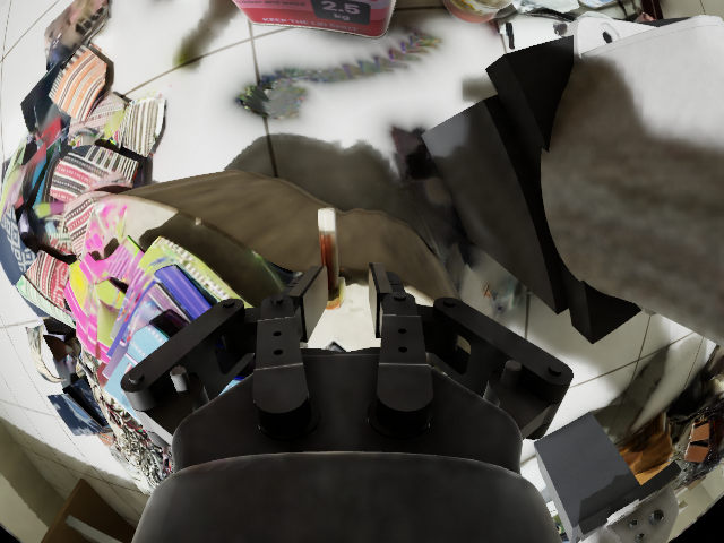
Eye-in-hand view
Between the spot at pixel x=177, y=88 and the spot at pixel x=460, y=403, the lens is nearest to the spot at pixel x=460, y=403.
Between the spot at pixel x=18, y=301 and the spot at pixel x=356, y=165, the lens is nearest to the spot at pixel x=356, y=165.
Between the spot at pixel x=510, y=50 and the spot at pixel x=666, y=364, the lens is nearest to the spot at pixel x=510, y=50.
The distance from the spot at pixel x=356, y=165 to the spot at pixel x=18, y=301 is 825mm.
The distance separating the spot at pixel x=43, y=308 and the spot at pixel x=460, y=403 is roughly 563mm.
